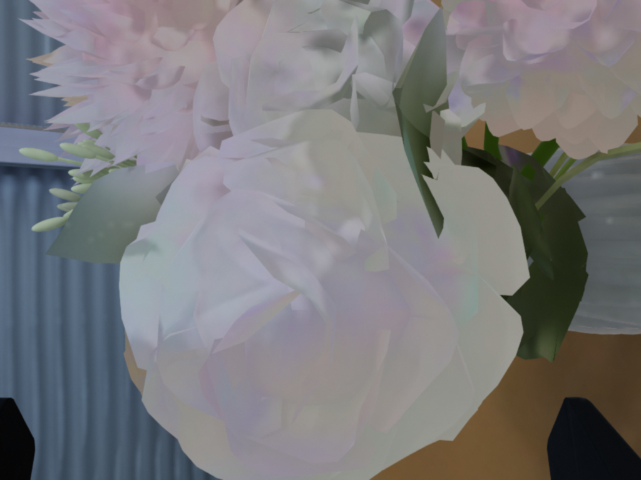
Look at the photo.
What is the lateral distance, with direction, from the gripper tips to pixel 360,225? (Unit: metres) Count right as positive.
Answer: +0.011
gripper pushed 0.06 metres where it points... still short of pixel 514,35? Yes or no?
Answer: no
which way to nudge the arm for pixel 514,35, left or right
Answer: right
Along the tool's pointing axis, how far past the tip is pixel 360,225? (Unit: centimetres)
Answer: 2.1
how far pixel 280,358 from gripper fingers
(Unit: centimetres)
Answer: 1.0
